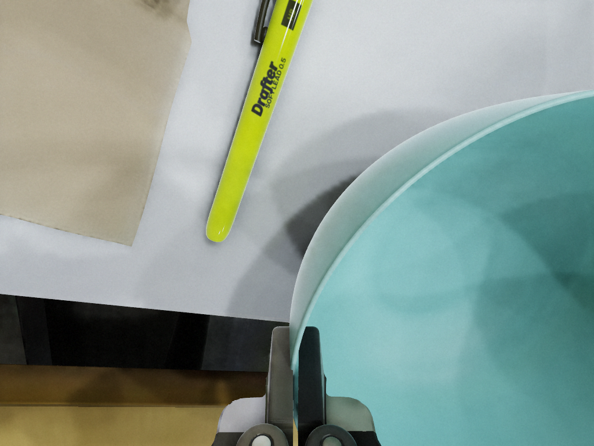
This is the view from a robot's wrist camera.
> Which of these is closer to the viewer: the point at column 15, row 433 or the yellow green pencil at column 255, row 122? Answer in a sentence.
Between the yellow green pencil at column 255, row 122 and the point at column 15, row 433, the nearer to the camera turns out to be the yellow green pencil at column 255, row 122.
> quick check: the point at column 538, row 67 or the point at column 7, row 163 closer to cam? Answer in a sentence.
Weighing the point at column 538, row 67 against the point at column 7, row 163 for camera distance, the nearer is the point at column 7, row 163.
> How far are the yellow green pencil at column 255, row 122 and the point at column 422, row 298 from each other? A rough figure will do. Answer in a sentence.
The yellow green pencil at column 255, row 122 and the point at column 422, row 298 are 5 inches apart.
